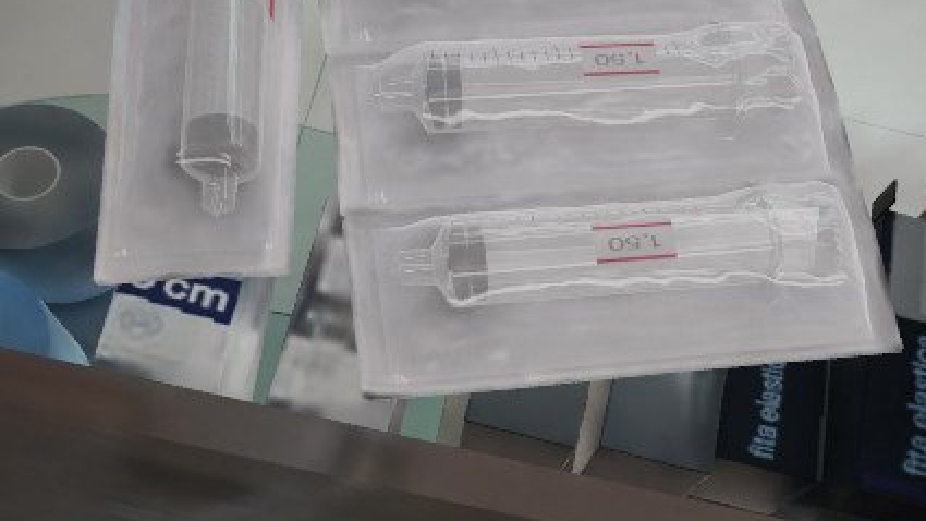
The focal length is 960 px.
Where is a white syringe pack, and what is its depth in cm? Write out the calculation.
Pixel: (218, 164)
Edge pixels: (107, 114), (298, 122)
Apparent span = √((298 - 107)² + (122 - 114)²) = 191 px
Real span ≈ 4.8 cm
Distance = focal length × real span / apparent span = 960 × 4.8 / 191 = 24.1 cm
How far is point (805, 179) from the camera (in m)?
0.276
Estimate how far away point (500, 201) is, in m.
0.259
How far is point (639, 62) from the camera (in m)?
0.251
